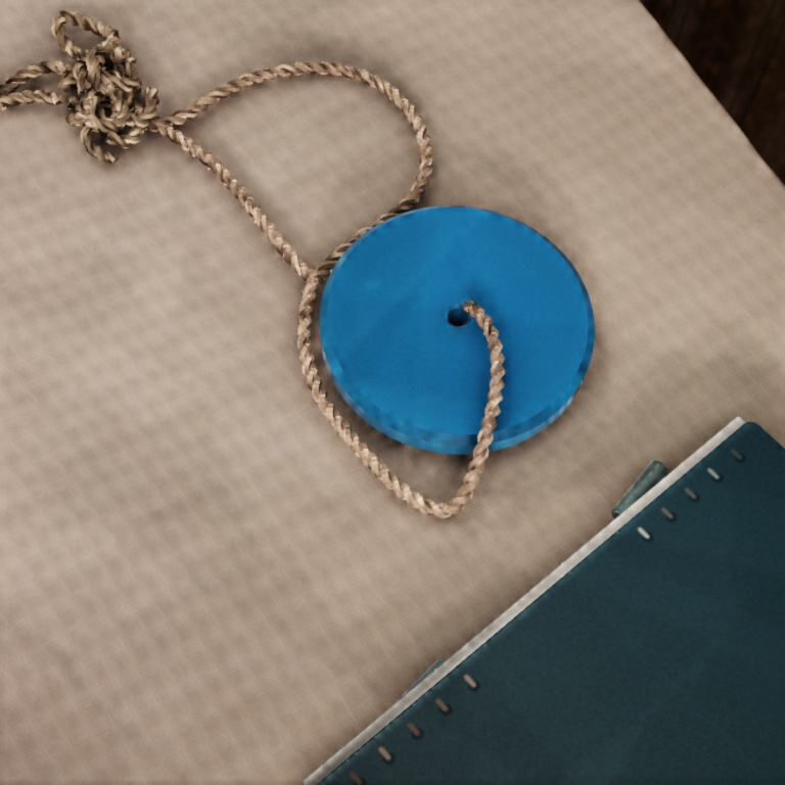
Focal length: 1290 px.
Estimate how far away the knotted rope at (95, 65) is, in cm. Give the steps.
Actual span ≈ 4.4 cm
Opposite edges: (66, 122), (114, 29)
Span in pixels = √((114 − 66)² + (122 − 29)²) = 105 px
Depth = focal length × actual span / span in pixels = 1290 × 4.4 / 105 = 54.1 cm
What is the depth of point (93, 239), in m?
0.515
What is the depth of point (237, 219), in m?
0.522
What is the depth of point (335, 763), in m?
0.415
